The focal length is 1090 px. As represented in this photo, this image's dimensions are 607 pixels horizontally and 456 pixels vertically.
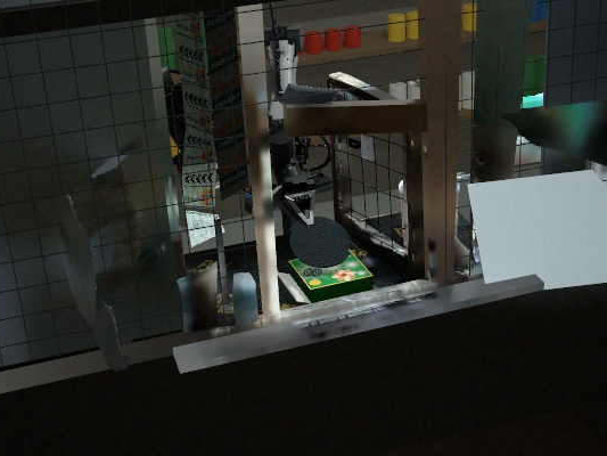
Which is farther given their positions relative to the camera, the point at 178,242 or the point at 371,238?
the point at 371,238

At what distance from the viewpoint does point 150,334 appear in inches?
81.80

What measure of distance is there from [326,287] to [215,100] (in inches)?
18.07

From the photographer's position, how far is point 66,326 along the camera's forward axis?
2.017 meters

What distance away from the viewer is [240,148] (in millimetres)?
1989

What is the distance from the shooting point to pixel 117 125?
189.2 centimetres

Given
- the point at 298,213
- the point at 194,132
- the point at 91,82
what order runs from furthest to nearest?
1. the point at 298,213
2. the point at 194,132
3. the point at 91,82

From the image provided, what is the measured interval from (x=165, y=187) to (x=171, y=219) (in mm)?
64

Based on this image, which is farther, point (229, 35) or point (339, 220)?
point (339, 220)

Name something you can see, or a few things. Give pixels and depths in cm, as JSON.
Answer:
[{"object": "black mosquito coil", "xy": [311, 247], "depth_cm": 221.9}]

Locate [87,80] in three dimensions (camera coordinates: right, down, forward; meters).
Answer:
(-0.367, -0.250, 1.843)

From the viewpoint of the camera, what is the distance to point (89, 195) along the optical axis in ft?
6.322

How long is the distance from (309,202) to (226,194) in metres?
0.313

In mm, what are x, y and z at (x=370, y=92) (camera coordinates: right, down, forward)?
(135, -272, 2188)

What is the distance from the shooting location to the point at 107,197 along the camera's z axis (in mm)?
1939

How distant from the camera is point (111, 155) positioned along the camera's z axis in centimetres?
191.0

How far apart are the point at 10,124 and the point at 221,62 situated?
0.376 metres

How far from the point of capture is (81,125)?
187.2 cm
